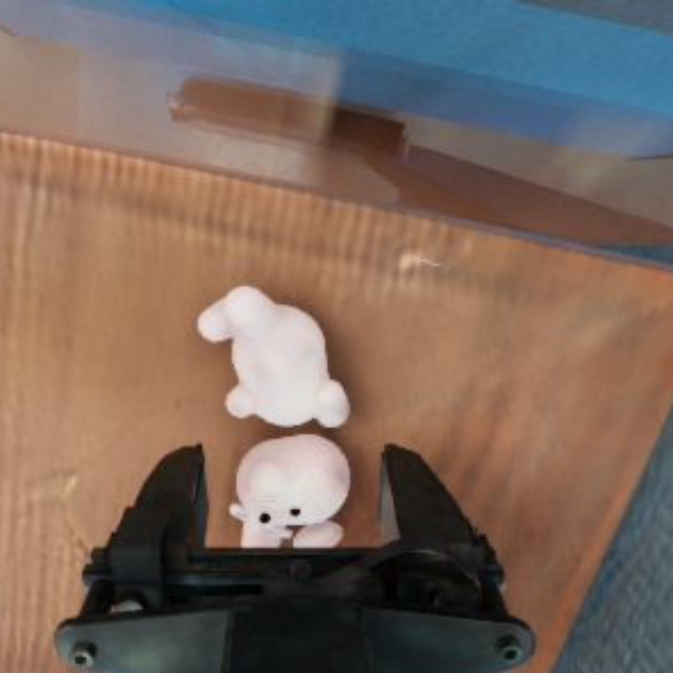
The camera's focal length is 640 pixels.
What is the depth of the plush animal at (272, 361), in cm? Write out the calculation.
True size ~ 2.9 cm
Edge pixels: (239, 374), (325, 342)
Size in the image = sqrt((325 - 239)**2 + (374 - 342)**2) = 92 px
Depth = focal length * true size / size in the image = 640 * 2.9 / 92 = 20.2 cm
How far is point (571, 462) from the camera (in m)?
0.239
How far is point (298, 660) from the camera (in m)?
0.120
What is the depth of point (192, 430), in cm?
23.2
